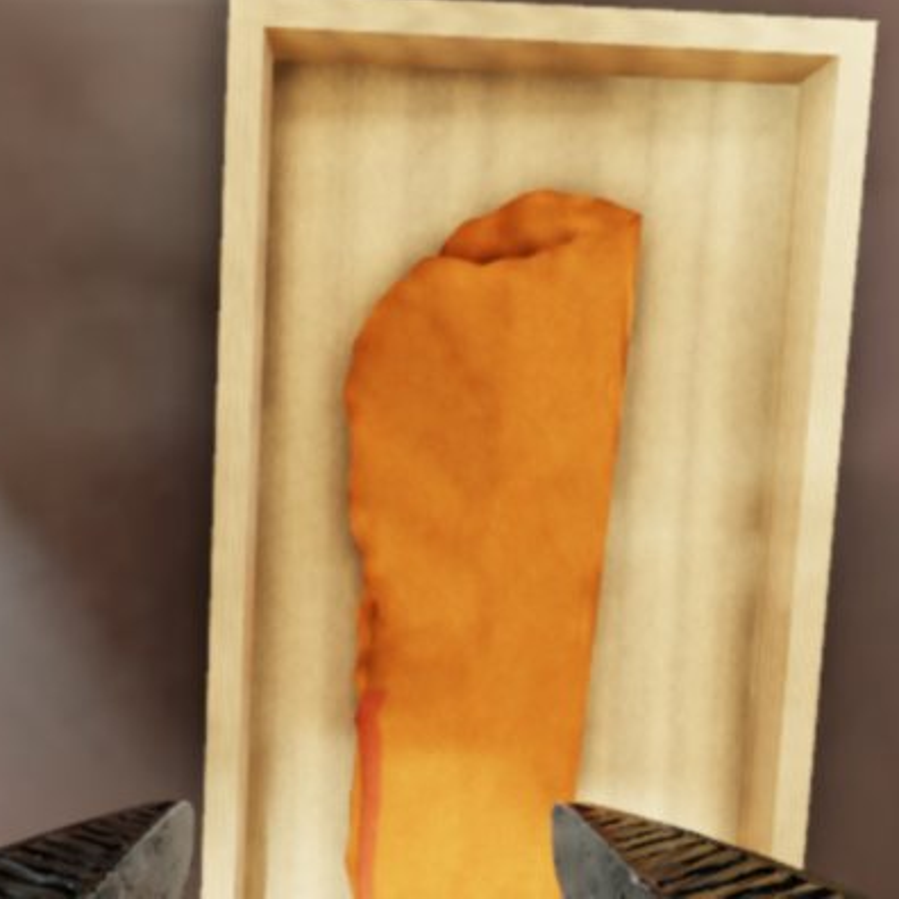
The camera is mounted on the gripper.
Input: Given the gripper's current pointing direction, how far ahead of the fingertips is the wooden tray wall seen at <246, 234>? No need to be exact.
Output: 5 centimetres
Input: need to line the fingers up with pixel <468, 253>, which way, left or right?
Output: right
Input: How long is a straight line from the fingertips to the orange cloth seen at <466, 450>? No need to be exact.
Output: 9 centimetres
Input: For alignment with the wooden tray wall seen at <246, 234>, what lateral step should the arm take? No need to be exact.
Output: 3 centimetres to the left
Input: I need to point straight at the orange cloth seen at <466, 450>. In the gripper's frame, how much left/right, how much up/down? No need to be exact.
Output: 2 centimetres to the right, 6 centimetres up
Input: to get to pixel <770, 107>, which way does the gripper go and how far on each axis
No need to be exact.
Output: 10 centimetres to the right, 15 centimetres up, 6 centimetres forward
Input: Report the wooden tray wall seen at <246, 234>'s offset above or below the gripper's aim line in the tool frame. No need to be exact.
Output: 11 centimetres up
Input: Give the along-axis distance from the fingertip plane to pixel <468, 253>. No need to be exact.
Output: 6 centimetres
